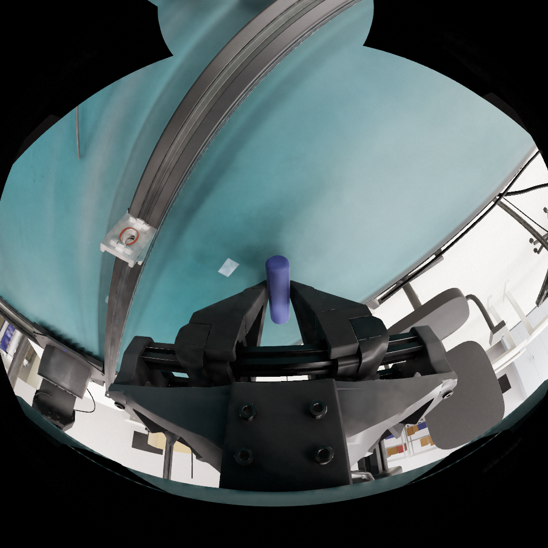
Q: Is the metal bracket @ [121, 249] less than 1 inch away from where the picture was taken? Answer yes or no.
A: no
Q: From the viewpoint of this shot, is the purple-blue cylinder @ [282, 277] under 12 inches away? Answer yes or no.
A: yes
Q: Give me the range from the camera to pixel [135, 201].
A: ~3.4 inches
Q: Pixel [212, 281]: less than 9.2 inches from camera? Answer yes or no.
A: yes
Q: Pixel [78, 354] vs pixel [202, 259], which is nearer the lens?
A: pixel [202, 259]
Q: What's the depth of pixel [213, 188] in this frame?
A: ~4.8 inches
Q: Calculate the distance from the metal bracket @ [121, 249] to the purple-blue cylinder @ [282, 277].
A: ~3.7 inches
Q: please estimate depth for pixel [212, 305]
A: ~4.1 inches
